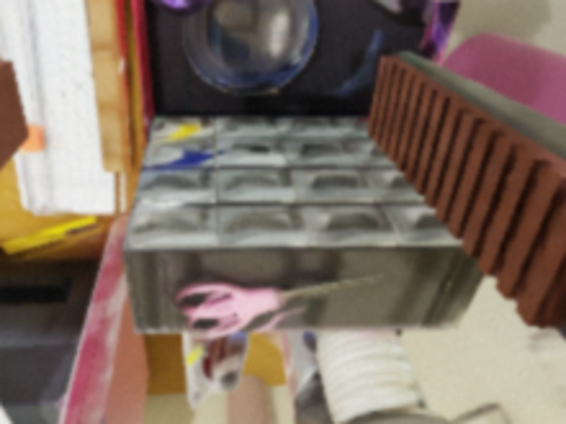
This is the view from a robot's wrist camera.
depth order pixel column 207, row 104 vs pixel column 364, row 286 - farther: Pixel column 207, row 104.
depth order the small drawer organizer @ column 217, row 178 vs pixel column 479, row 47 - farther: Pixel column 479, row 47.
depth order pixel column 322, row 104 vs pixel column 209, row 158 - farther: Pixel column 322, row 104.
